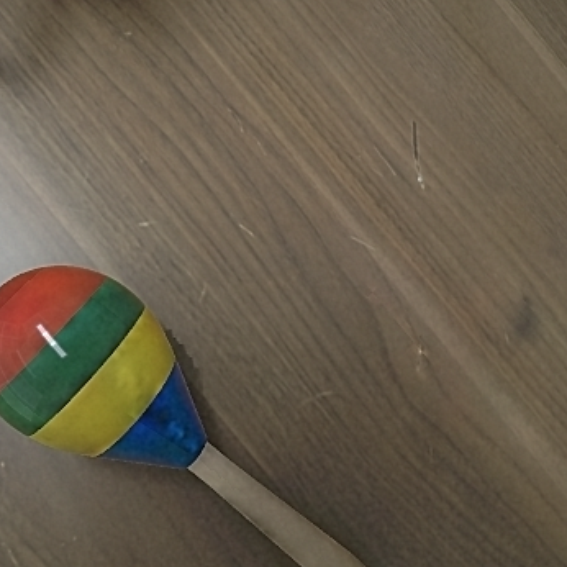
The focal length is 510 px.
The distance of pixel (166, 172) from the maraca seen at (118, 366) is about 103 mm.
Relative to the camera, the maraca seen at (118, 366) sits at a depth of 163 mm.
The vector from pixel (328, 354) to pixel (195, 77) has a length of 148 mm.
In the comparison between pixel (456, 418) and pixel (64, 400), the closer to the camera is pixel (64, 400).
The camera is separated from pixel (328, 354) by 243 mm.
In terms of distance to the camera, between pixel (195, 77) and pixel (282, 523) the larger belongs to pixel (195, 77).
